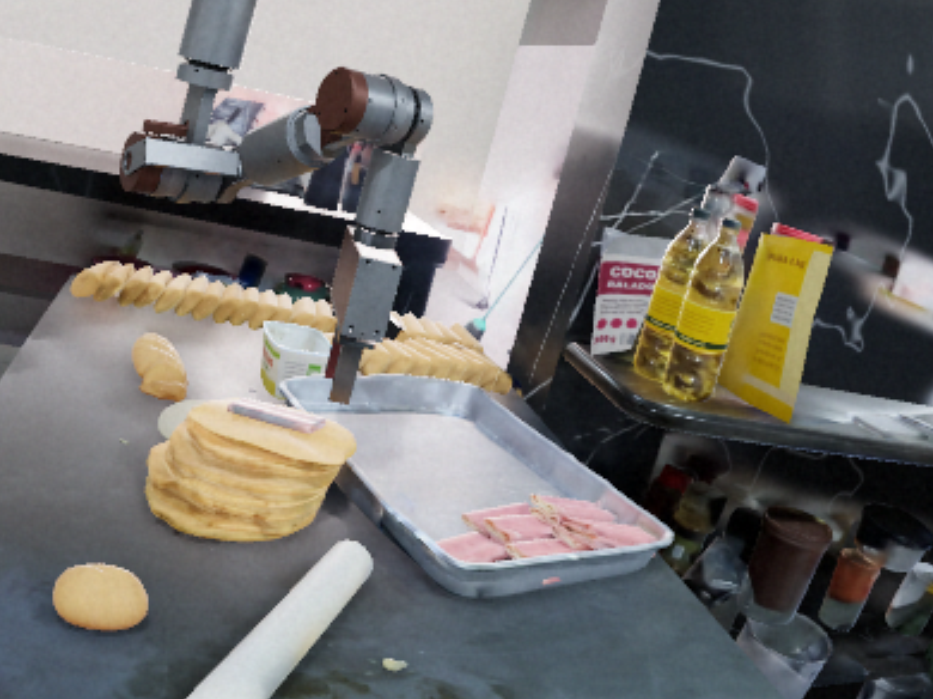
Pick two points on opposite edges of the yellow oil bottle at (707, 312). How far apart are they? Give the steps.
Real span ≈ 24.5 cm
Opposite edges: (684, 399), (729, 234)
Apparent span = sqrt((729 - 684)^2 + (399 - 234)^2) = 171 px
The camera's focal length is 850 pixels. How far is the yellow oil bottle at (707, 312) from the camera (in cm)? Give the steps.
Depth = focal length * real span / apparent span = 850 * 24.5 / 171 = 121.8 cm
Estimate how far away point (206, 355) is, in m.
1.24
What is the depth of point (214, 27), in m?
0.95
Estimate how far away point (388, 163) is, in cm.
85.1
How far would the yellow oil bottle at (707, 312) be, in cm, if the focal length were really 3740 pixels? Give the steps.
Depth = focal length * real span / apparent span = 3740 * 24.5 / 171 = 535.8 cm
